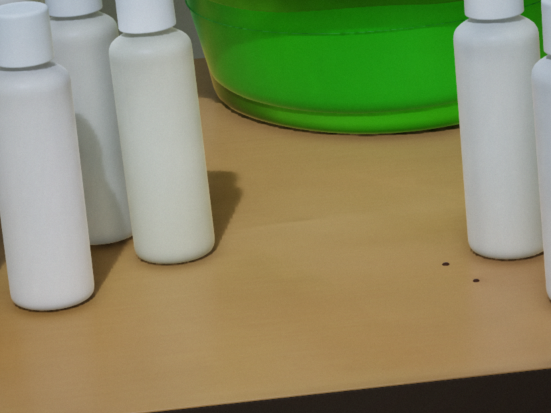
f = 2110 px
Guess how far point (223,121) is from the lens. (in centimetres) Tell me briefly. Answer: Roughly 116.8 centimeters from the viewpoint.
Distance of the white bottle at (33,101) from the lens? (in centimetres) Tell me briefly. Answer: Somewhere near 89.2 centimeters.
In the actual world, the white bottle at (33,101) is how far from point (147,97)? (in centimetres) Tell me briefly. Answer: It's about 6.7 centimeters.
